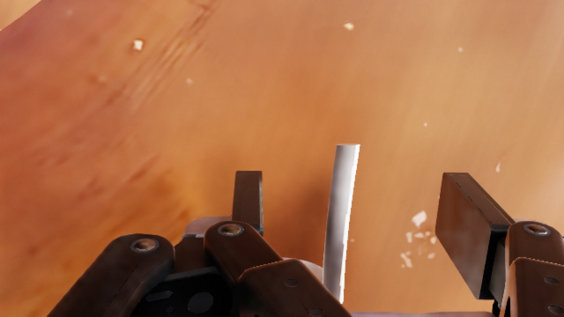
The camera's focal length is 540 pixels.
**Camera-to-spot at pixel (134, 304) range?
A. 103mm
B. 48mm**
A.

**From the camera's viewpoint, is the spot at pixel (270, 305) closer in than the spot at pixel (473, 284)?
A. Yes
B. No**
A.

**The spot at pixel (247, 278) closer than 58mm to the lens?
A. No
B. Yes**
A.

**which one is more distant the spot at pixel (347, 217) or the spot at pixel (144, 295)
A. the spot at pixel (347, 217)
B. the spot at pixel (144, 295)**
A.

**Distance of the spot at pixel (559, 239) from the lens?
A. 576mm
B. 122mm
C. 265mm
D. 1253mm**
B.

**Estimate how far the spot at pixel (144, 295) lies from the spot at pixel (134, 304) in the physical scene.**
4mm

